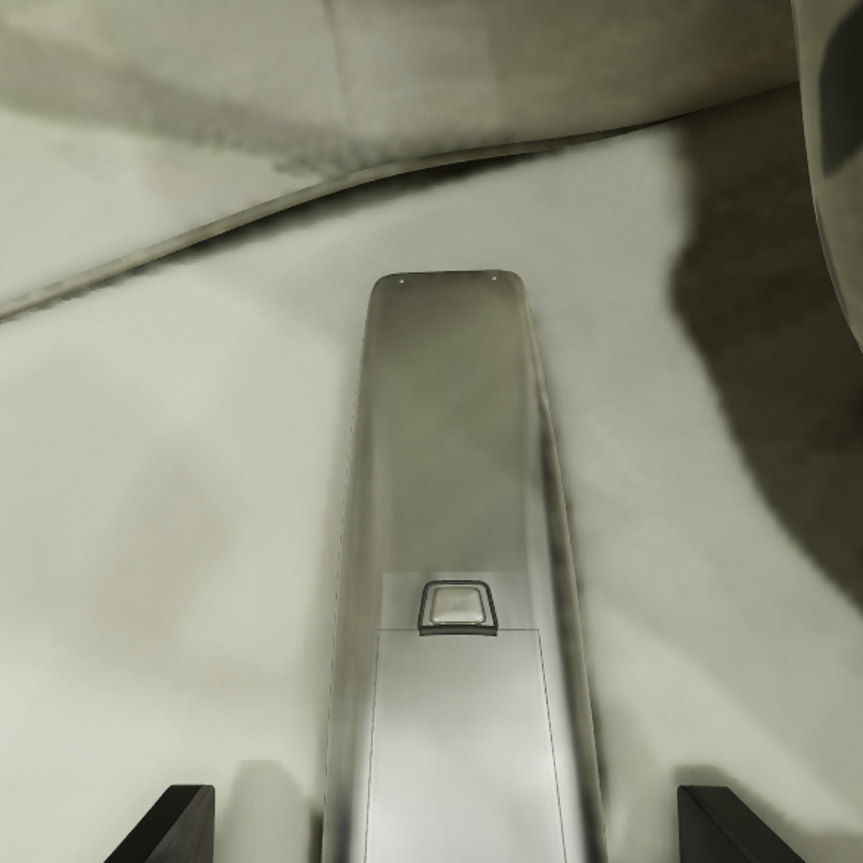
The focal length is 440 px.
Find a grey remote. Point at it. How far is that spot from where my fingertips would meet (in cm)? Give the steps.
Where the fingertips would meet: pixel (444, 809), depth ≈ 7.5 cm
Grey remote: pixel (430, 648), depth ≈ 6.8 cm
Forward = object depth − fingertip depth = 6.8 − 7.5 = -0.7 cm
Right of the fingertips ≈ -0.2 cm
Down from the fingertips ≈ -3.1 cm
Straight-line distance = √(forward² + right² + down²) = √((-0.7)² + (-0.2)² + (-3.1)²) = 3.2 cm
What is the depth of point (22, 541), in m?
0.103
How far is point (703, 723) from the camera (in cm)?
7.9
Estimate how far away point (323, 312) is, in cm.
14.0
